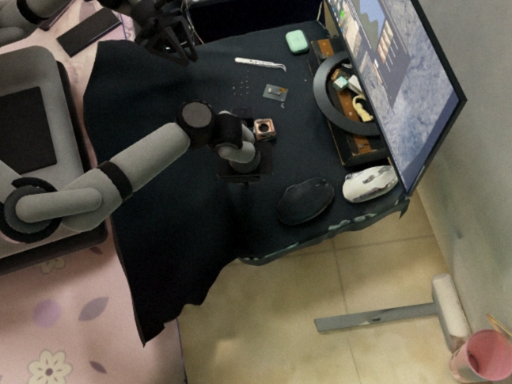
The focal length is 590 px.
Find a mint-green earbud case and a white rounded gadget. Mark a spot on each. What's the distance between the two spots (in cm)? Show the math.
Mint-green earbud case: pixel (299, 37), depth ≈ 134.2 cm
White rounded gadget: pixel (364, 187), depth ≈ 117.6 cm
Gap in the image plane ≈ 36.0 cm
Depth gap = 134.2 − 117.6 = 16.6 cm
Distance = √(gap in the image plane² + depth gap²) = √(36.0² + 16.6²) = 39.6 cm
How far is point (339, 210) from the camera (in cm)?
118.8
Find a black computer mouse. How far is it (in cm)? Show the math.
Location: (305, 206)
Edges: (277, 211), (333, 190)
Span in the image = √((333 − 277)² + (211 − 190)²) = 60 px
Physical span ≈ 12.4 cm
Depth = focal length × physical span ÷ span in the image = 590 × 12.4 ÷ 60 = 121.9 cm
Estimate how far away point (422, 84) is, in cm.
87.0
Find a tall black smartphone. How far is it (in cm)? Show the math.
Location: (71, 42)
Edges: (63, 48), (114, 14)
Span in the image = √((114 − 63)² + (48 − 14)²) = 61 px
Physical span ≈ 16.4 cm
Depth = focal length × physical span ÷ span in the image = 590 × 16.4 ÷ 61 = 158.6 cm
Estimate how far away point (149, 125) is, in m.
1.292
